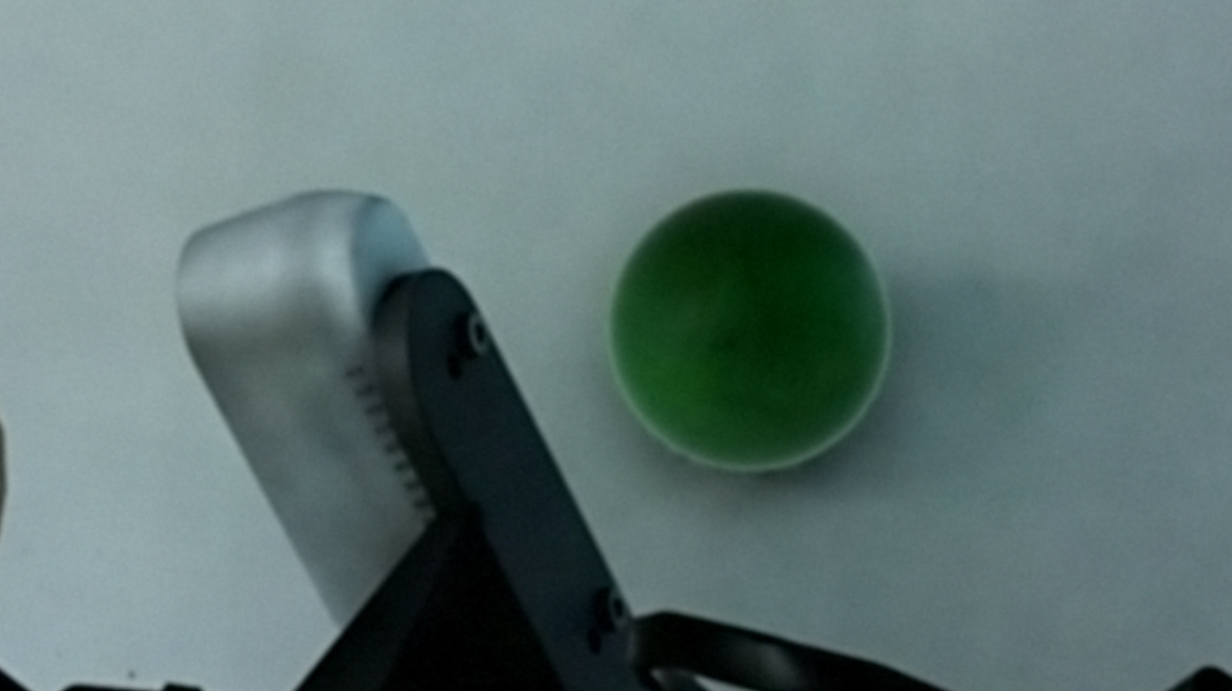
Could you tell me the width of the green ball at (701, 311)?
Close to 44 mm.
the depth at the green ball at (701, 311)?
I'd say 1024 mm.
